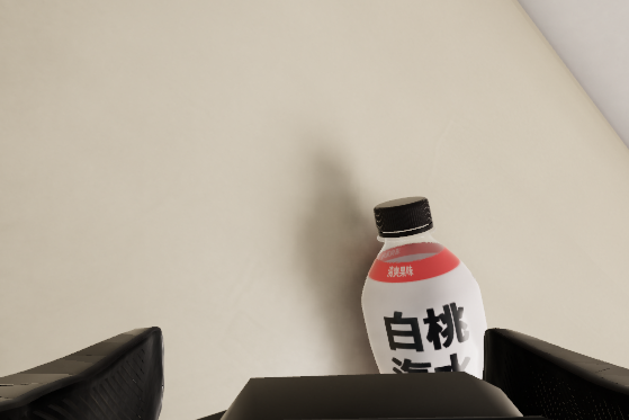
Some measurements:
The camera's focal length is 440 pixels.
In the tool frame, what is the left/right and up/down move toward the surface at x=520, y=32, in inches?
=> right by 7.1 and up by 6.3
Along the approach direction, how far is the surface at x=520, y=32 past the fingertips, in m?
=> 0.274
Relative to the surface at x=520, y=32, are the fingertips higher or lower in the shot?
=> lower
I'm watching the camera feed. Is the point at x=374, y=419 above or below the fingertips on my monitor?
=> below
